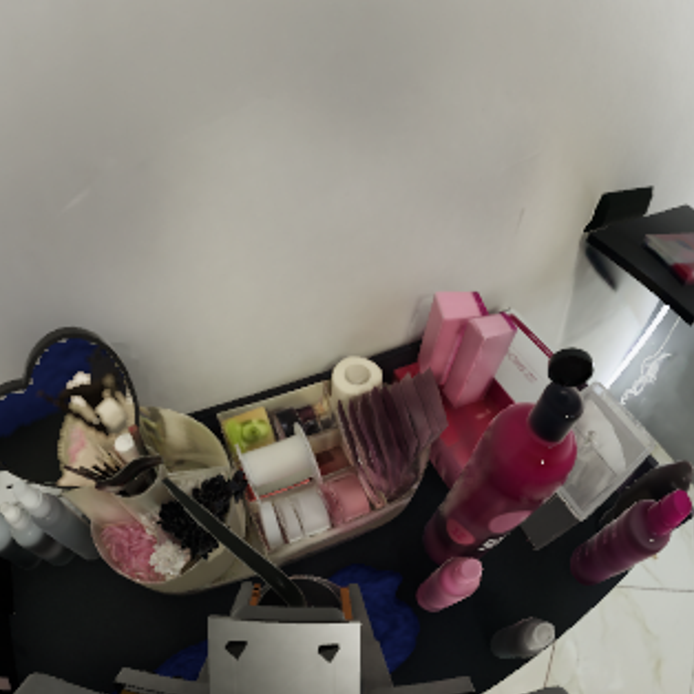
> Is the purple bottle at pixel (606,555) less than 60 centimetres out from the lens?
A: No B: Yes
B
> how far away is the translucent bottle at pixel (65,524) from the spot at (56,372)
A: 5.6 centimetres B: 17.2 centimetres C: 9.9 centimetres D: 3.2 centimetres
B
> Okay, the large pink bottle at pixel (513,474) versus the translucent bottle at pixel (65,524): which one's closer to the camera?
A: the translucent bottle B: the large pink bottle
B
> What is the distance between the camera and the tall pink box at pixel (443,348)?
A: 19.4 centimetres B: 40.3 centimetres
B
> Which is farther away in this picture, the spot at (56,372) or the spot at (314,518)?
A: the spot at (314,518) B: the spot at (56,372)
A
